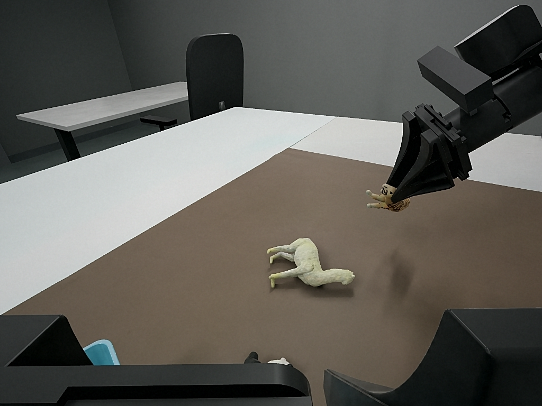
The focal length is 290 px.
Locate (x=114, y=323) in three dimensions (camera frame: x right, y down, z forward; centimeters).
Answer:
(-23.3, 18.0, 43.7)

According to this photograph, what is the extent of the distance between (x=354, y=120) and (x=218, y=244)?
3.162ft

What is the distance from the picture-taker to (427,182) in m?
0.394

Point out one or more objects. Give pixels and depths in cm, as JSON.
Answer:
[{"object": "cream white animal toy", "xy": [306, 254], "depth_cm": 47.8}, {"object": "yellow tiger toy", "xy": [386, 187], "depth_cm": 42.8}]

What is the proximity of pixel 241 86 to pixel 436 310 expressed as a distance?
1.822 metres

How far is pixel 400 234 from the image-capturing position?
22.88 inches

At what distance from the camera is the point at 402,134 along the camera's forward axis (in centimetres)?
110.8

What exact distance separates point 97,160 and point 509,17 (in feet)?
3.688

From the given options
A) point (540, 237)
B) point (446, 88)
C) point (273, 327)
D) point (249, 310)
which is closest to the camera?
point (446, 88)

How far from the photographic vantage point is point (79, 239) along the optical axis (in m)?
0.621

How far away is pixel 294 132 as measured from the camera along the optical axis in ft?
3.914

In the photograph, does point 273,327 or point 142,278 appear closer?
point 273,327

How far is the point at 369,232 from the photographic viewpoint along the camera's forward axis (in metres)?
0.591

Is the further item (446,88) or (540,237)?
(540,237)

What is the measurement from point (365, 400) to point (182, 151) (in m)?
1.069

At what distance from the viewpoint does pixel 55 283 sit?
51.1 cm

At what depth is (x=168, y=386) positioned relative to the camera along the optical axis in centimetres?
3.5

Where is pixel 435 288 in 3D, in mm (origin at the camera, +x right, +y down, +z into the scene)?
(257, 134, 458)
